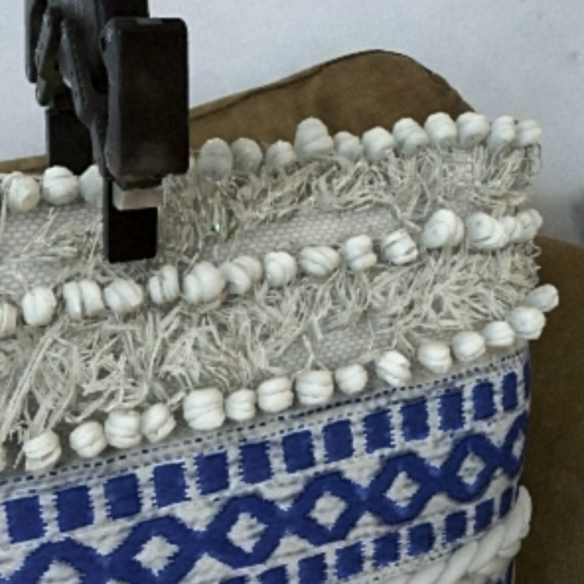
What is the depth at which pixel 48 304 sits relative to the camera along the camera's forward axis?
380 mm

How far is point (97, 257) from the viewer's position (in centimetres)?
39.8

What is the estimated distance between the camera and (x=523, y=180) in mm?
506

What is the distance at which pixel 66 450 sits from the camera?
40.4 cm

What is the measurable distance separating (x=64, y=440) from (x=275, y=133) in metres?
0.402

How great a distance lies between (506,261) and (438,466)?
0.109 m

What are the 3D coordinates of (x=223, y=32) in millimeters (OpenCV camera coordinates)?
(-69, -264, 938)

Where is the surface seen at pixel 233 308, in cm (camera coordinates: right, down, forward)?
(-2.6, 0.7, 42.0)

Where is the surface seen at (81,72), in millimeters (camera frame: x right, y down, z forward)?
(-83, -87, 365)

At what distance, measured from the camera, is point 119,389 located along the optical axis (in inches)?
15.73

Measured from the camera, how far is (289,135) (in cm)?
74.6

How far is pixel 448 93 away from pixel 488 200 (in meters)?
0.333

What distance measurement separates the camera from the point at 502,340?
464 mm

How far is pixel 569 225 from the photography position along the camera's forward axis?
122.8 cm

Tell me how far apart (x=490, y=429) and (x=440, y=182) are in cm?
13.0

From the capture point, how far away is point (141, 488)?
1.375 ft
